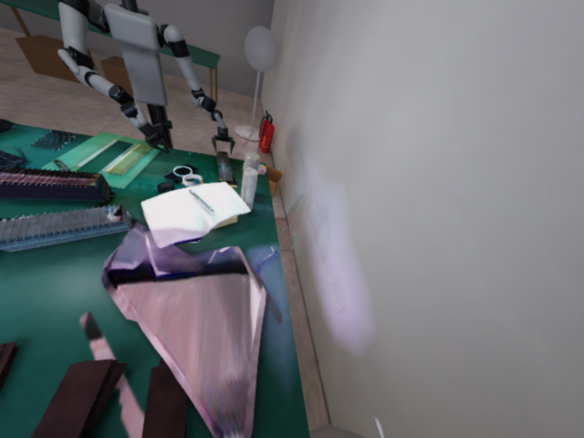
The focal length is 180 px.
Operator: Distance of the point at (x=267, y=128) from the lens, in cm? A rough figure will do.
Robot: 252 cm
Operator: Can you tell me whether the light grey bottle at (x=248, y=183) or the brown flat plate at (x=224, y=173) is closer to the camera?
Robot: the light grey bottle
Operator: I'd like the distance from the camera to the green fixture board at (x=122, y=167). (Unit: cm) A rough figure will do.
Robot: 82 cm
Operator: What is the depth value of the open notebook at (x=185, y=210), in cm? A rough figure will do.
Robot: 69 cm
